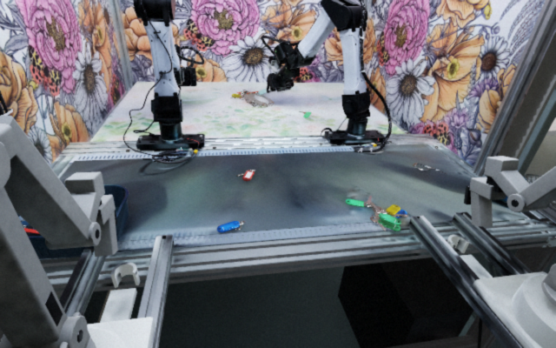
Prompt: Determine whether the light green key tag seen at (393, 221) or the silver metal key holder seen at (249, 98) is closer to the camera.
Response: the light green key tag

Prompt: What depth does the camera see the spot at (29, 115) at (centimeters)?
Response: 76.9 centimeters

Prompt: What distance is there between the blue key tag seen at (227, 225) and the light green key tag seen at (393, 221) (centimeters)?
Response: 36.7 centimeters

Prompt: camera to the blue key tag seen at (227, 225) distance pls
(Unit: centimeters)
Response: 65.3 centimeters

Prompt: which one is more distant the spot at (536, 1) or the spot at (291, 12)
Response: the spot at (291, 12)

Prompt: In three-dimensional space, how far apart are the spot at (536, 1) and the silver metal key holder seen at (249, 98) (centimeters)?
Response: 98.7 centimeters

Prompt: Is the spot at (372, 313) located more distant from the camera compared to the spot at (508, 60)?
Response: yes

